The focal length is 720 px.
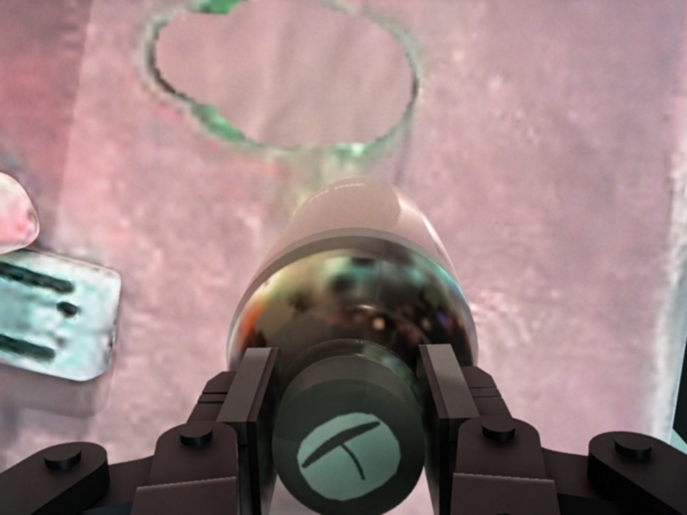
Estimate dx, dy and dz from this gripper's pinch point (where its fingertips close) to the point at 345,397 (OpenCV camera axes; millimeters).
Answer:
(-1, -4, -17)

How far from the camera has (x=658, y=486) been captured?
0.094m

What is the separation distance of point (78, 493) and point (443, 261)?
0.376 feet

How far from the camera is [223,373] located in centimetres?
14.8

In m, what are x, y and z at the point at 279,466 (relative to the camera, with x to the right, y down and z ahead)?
(-0.012, 0.039, 0.135)

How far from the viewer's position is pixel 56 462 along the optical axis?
0.102 m

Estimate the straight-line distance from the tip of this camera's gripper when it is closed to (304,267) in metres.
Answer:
0.033

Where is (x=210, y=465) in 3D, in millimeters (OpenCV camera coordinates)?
(-19, 29, 102)

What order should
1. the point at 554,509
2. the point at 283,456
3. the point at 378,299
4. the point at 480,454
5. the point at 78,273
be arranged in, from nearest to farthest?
the point at 554,509, the point at 480,454, the point at 283,456, the point at 378,299, the point at 78,273

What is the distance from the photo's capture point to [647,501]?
3.67 inches

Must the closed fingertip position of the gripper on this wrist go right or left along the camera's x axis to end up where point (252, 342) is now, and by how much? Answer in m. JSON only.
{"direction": "left", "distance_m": 0.022}

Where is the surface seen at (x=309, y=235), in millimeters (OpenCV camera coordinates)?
(-9, -6, 185)

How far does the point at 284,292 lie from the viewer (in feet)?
0.533

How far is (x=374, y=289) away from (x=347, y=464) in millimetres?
40

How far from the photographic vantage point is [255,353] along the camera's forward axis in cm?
14.7

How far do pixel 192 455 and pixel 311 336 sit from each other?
0.171 feet

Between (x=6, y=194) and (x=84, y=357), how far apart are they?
9.5cm

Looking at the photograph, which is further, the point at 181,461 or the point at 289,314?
the point at 289,314

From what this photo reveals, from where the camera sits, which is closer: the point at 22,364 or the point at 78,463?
the point at 78,463

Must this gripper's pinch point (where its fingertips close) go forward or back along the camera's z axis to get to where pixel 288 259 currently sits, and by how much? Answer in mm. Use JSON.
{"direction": "forward", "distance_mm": 23}

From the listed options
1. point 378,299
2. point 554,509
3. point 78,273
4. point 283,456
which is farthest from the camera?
point 78,273

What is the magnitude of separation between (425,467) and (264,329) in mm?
46

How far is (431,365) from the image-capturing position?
0.138 meters

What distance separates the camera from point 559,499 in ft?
0.336

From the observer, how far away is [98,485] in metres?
0.103

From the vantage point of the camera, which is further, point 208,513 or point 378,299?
point 378,299

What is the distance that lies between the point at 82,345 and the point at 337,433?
279 mm
